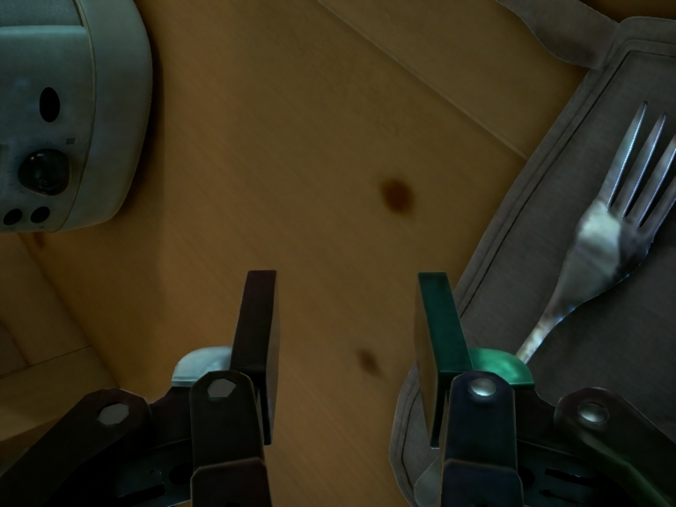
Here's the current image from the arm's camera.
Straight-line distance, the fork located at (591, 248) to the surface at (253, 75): 0.180 m.
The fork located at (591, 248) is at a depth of 0.207 m.
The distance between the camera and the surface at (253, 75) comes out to 0.318 m.
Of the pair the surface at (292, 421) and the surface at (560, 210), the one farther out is the surface at (292, 421).
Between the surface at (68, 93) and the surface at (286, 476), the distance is 0.224 m.
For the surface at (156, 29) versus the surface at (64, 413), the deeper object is the surface at (64, 413).
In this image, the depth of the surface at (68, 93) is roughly 0.332 m.
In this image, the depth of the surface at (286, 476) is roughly 0.360 m.
